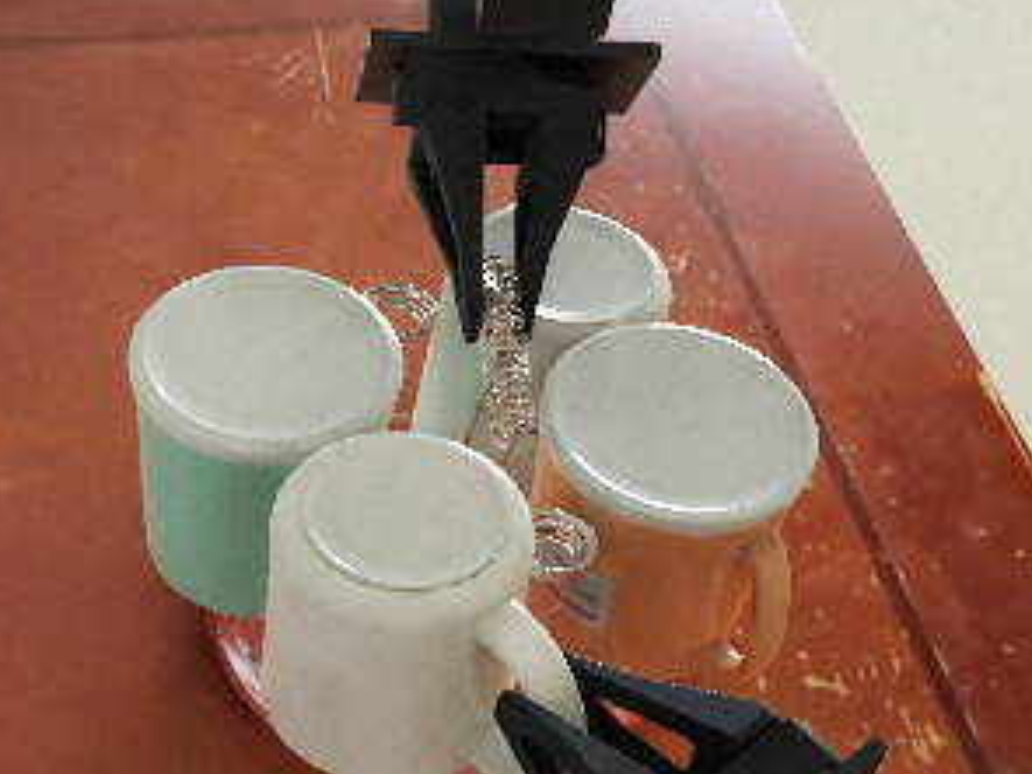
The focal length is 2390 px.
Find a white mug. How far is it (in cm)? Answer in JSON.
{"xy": [344, 688], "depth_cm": 79.6}
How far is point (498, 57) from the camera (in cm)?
83.2
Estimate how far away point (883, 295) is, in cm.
110.4
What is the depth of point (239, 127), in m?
1.149
